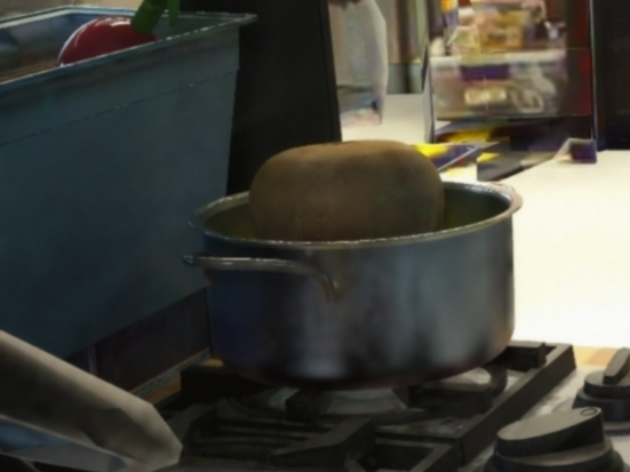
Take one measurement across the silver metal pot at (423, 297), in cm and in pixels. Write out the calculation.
Actual span ≈ 12.1 cm
Opposite edges: (207, 298), (514, 275)
Span in pixels = sqrt((514 - 207)^2 + (298 - 275)^2) = 308 px
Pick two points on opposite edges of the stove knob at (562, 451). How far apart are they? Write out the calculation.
Actual span ≈ 4.6 cm
Opposite edges: (484, 465), (612, 443)
Span in pixels = sqrt((612 - 484)^2 + (465 - 443)^2) = 130 px
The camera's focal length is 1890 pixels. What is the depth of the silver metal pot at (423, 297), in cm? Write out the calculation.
Distance from the camera = focal length * actual span / span in pixels = 1890 * 12.1 / 308 = 74.2 cm
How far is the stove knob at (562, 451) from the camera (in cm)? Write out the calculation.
Distance from the camera = focal length * actual span / span in pixels = 1890 * 4.6 / 130 = 66.9 cm
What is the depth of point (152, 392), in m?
0.87
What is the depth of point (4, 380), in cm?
10.8
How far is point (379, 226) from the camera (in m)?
0.72
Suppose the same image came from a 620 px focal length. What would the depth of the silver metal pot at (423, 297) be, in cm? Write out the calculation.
Distance from the camera = focal length * actual span / span in pixels = 620 * 12.1 / 308 = 24.4 cm
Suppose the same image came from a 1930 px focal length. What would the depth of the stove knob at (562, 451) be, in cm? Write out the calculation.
Distance from the camera = focal length * actual span / span in pixels = 1930 * 4.6 / 130 = 68.3 cm
